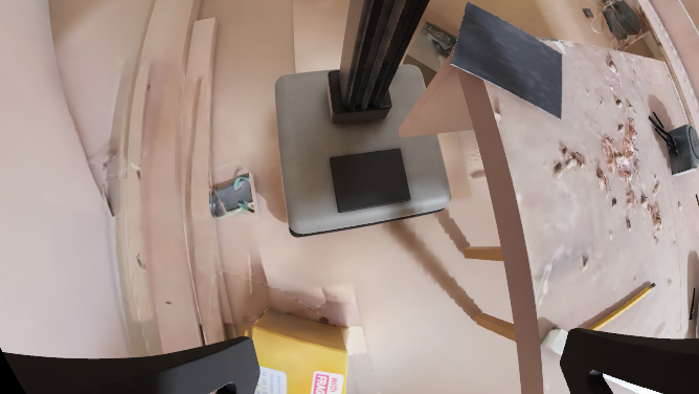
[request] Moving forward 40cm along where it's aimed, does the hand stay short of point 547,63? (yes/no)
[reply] no
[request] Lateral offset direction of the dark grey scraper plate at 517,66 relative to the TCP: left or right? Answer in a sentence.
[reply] To center on the dark grey scraper plate at 517,66, the arm must translate right.
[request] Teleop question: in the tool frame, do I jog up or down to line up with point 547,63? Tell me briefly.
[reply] Shift up.
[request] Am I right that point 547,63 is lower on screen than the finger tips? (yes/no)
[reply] No.
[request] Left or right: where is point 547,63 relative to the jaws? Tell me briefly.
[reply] To center on point 547,63, the arm must translate right.
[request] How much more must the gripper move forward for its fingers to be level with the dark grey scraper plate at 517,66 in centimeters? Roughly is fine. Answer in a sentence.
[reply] The forward offset of the dark grey scraper plate at 517,66 from the gripper's fingertips along the gripper's pointing direction is 21cm.
